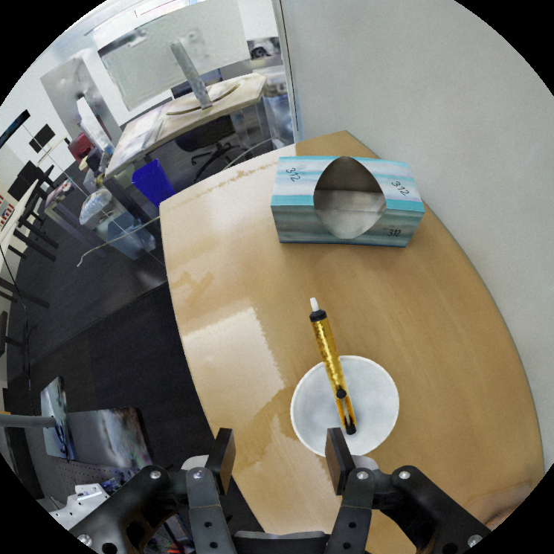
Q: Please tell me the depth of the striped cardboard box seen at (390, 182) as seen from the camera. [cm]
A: 30 cm
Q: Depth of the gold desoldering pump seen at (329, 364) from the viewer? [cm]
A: 23 cm
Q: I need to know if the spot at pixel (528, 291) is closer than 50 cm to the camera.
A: yep
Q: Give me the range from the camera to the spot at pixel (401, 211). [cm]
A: 28 cm
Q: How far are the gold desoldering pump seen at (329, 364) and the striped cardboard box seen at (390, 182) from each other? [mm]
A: 275 mm
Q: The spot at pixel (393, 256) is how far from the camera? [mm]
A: 353 mm
